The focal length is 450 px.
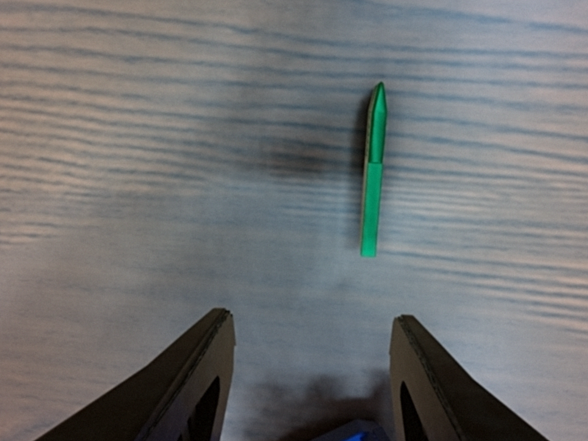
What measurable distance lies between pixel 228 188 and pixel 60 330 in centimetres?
8.4

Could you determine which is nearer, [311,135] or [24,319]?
[311,135]

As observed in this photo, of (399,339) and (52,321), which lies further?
(52,321)

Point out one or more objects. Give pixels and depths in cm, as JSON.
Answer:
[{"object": "green bar", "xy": [370, 214], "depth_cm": 12.3}]

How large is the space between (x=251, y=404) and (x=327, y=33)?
13.1 cm

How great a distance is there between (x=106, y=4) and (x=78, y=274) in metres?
0.091

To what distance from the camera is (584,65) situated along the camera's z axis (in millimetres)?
126

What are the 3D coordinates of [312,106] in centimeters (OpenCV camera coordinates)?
(0.6, -3.5, 13.8)

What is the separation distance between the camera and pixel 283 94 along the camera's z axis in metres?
0.139

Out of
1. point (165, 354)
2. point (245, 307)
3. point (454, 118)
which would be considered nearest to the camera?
point (165, 354)

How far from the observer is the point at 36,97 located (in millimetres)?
149

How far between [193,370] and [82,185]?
10.4 centimetres

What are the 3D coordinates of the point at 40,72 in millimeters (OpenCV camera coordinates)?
(-82, -48, 146)

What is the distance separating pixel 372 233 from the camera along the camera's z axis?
0.124m

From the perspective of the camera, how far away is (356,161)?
141 mm

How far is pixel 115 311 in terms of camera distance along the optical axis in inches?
6.50

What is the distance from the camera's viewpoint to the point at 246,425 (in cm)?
17.0

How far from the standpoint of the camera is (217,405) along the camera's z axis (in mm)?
90
